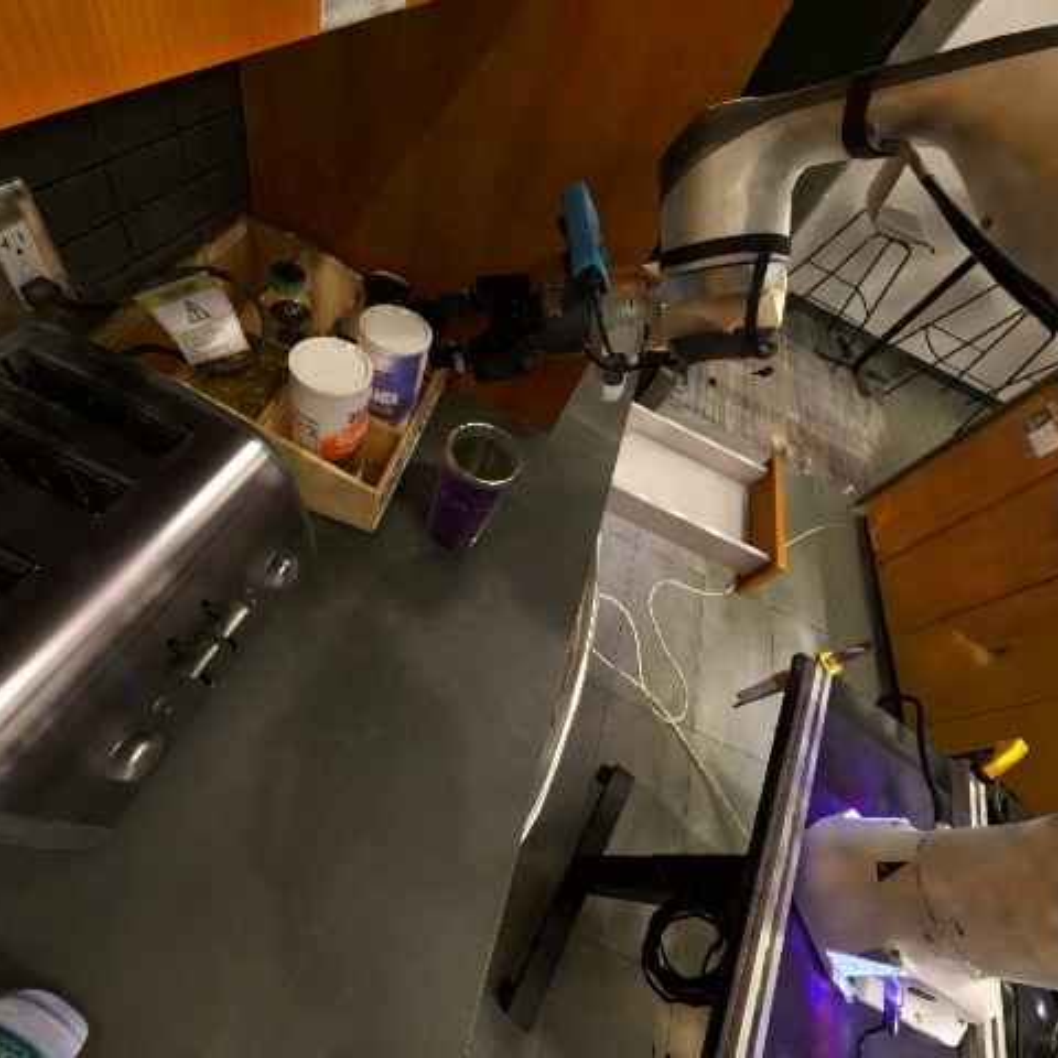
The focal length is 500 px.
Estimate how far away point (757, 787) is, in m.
1.53
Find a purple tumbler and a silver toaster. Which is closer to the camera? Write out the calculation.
Purple tumbler: at (483, 474), depth ≈ 59.9 cm
Silver toaster: at (16, 640), depth ≈ 27.4 cm
Comparison: 27.4 < 59.9
Closer to the camera: silver toaster
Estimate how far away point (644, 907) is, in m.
1.26
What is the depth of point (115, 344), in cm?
49.5
